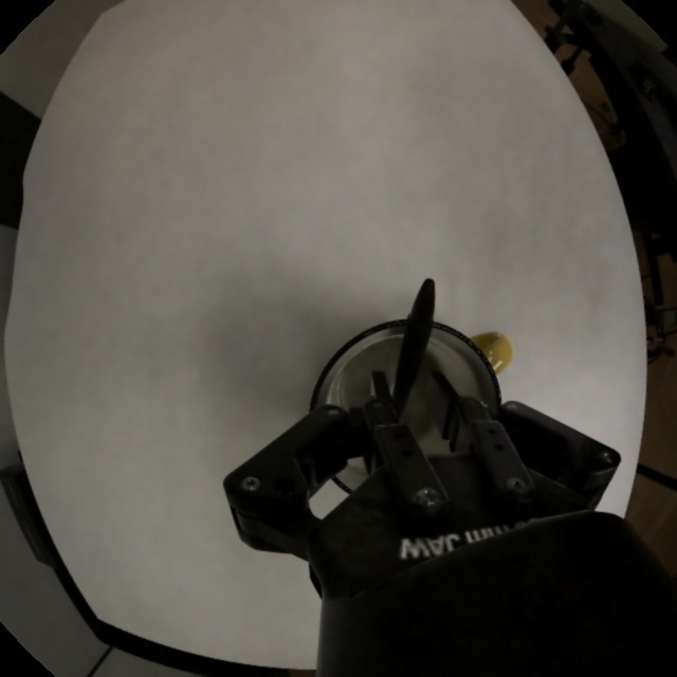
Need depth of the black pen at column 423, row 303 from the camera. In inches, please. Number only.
4.5
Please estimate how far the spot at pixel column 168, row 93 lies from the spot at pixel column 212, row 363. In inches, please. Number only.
12.1
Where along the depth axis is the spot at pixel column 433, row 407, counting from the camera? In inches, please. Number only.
6.0
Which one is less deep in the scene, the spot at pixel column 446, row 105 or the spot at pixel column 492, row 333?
spot at pixel column 492, row 333
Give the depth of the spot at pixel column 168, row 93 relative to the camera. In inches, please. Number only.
8.8
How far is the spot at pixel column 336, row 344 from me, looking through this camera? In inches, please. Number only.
8.8
